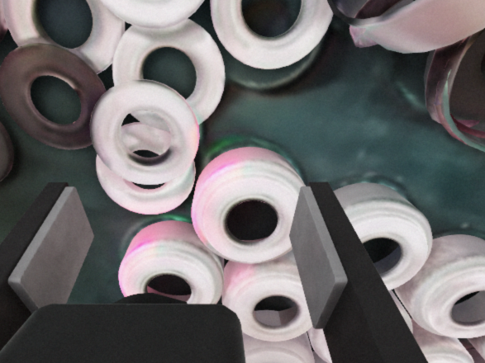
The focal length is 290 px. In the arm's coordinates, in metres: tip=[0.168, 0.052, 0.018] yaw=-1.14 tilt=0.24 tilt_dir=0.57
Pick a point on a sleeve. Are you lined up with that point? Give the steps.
Sleeve: at (477, 271)
Going straight down, the gripper lands at: (202, 150)
Error right in the image ≈ 0.161 m
Error up in the image ≈ -0.063 m
Image right, in the arm's axes = (cos(yaw), sin(yaw)) = (cos(-1.14), sin(-1.14)) = (0.418, -0.909)
Image up, in the arm's axes = (-sin(yaw), cos(yaw)) = (0.909, 0.418)
Move = error right * image right + error up * image up = 0.161 * (0.418, -0.909) + (-0.063) * (0.909, 0.418) = (0.010, -0.173) m
Goal = tip + move = (0.168, 0.052) + (0.010, -0.173) = (0.178, -0.121) m
Distance to move = sqrt(0.010^2 + (-0.173)^2) = 0.173 m
Lined up (within 0.02 m)? 0.173 >= 0.02, so no
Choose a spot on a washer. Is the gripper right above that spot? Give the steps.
Washer: at (129, 162)
Going straight down, the gripper lands at: (202, 150)
Error right in the image ≈ -0.041 m
Error up in the image ≈ -0.002 m
Image right, in the arm's axes = (cos(yaw), sin(yaw)) = (cos(-1.14), sin(-1.14)) = (0.418, -0.909)
Image up, in the arm's axes = (-sin(yaw), cos(yaw)) = (0.909, 0.418)
Move = error right * image right + error up * image up = -0.041 * (0.418, -0.909) + (-0.002) * (0.909, 0.418) = (-0.019, 0.036) m
Goal = tip + move = (0.168, 0.052) + (-0.019, 0.036) = (0.149, 0.088) m
Distance to move = sqrt((-0.019)^2 + 0.036^2) = 0.041 m
Lined up (within 0.02 m)? 0.041 >= 0.02, so no
